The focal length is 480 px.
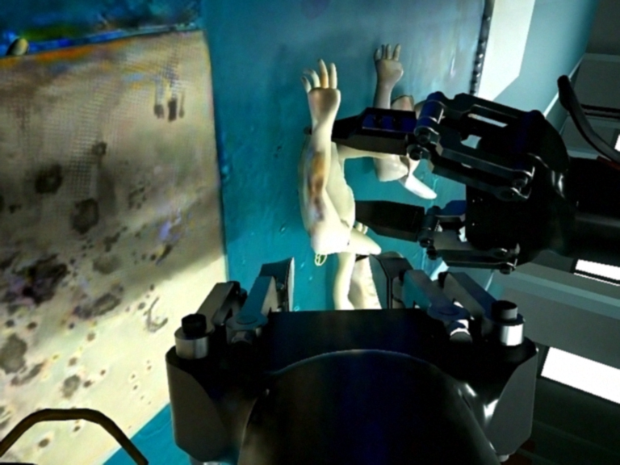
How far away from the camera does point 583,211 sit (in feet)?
0.707

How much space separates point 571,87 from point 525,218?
0.212 ft

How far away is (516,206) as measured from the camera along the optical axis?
235 mm

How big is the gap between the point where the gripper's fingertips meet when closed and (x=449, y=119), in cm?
9.0

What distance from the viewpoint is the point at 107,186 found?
0.164 metres

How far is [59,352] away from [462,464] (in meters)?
0.144

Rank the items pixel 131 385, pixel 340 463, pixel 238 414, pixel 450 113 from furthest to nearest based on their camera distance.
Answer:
pixel 450 113 → pixel 131 385 → pixel 238 414 → pixel 340 463

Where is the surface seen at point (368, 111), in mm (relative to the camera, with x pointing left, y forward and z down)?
(-30, 247, -62)

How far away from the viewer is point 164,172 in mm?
186

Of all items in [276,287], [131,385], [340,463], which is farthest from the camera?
[131,385]

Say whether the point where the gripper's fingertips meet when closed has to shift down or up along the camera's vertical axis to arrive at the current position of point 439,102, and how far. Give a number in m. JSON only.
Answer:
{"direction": "up", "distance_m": 0.074}

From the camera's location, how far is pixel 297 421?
77 millimetres

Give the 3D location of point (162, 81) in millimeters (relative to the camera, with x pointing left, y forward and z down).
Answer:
(53, 175, -54)

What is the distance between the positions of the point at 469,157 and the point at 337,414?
0.536ft

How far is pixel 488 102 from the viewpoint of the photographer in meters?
0.227

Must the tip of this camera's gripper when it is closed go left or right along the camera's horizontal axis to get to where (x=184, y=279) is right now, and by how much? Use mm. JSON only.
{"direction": "left", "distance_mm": 66}

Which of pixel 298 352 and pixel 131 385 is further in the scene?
pixel 131 385

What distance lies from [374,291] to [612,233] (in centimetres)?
20.7

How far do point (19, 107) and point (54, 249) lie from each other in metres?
0.044

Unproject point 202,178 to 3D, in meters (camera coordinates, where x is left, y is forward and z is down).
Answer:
(0.046, 0.207, -0.023)

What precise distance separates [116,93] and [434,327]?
123mm

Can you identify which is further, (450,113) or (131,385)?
(450,113)

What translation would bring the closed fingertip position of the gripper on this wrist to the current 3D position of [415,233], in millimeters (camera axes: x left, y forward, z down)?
(-53, 57, -13)

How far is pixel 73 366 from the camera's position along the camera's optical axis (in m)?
0.171

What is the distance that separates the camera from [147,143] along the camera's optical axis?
0.175 meters

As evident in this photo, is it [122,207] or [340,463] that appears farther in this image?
[122,207]

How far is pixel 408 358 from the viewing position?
0.305ft
